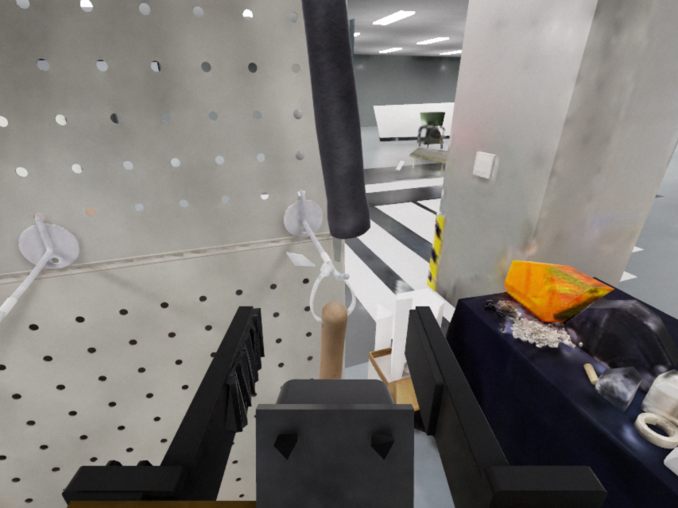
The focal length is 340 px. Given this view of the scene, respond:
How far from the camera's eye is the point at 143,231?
24.4 cm

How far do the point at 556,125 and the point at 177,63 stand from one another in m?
1.87

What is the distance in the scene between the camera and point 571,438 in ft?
3.15

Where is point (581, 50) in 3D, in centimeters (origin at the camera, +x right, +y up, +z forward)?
(103.2, 87.0, 148.1)

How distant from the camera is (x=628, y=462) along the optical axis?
82.1cm

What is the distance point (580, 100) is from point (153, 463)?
2.00 metres

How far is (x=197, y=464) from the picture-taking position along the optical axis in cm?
9.4

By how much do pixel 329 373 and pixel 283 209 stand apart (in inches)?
5.11

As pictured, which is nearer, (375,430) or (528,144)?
(375,430)

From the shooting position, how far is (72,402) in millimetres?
277

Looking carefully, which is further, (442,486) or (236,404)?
(442,486)

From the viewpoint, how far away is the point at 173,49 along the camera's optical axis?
0.678 ft

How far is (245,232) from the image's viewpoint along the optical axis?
0.27 m

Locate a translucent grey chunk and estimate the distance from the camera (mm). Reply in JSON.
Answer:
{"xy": [614, 384], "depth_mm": 927}

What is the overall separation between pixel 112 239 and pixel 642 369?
1.28 m

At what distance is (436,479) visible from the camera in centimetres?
144.0

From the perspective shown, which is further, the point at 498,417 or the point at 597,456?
the point at 498,417

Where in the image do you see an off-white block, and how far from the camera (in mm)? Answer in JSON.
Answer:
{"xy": [662, 395], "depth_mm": 874}

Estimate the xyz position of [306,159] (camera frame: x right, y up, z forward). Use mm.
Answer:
(-25, 73, 261)
